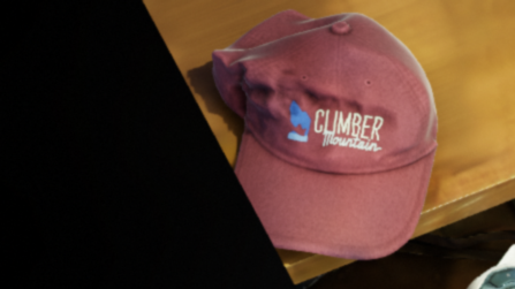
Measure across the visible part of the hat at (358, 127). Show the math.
True size ≈ 18.0 cm
Endpoints: (238, 154), (436, 111)
Size in the image = √((436 − 238)² + (154 − 111)²) = 203 px
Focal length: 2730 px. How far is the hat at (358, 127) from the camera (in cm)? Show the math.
Distance from the camera = focal length × true size ÷ size in the image = 2730 × 18.0 ÷ 203 = 242.1 cm
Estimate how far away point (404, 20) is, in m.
2.50
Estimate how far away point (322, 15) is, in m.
2.51
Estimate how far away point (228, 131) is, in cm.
243.6
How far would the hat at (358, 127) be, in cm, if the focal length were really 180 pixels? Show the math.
Distance from the camera = focal length × true size ÷ size in the image = 180 × 18.0 ÷ 203 = 16.0 cm
